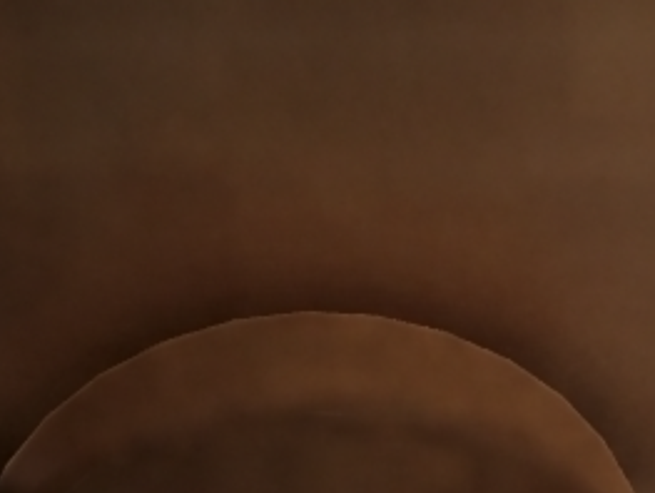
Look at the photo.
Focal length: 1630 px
[request] Where along the depth axis is point (x=613, y=419), counting from the camera? (in cm) No need to be exact.
[reply] 10
[request] Tell me the distance between the camera and point (x=83, y=319). (in cm) No need to be exact.
[reply] 10
[request] I'd like the distance from the camera to point (x=404, y=33). (in cm) No need to be exact.
[reply] 9
[request] Estimate the distance from the camera to point (x=285, y=337). (in cm) No need to be exact.
[reply] 8
[request] Estimate how far from the lens point (x=494, y=379) is. (in cm) No need to be exact.
[reply] 8
[request] Judging from the image, how far is point (x=596, y=464) from point (x=83, y=319)? (in cm) No need to be exact.
[reply] 3
[request] Range to point (x=566, y=158)? (in cm) No need to be exact.
[reply] 9
[request] From this vantage point, how far off is point (x=596, y=464)? (in cm) No need to be exact.
[reply] 8
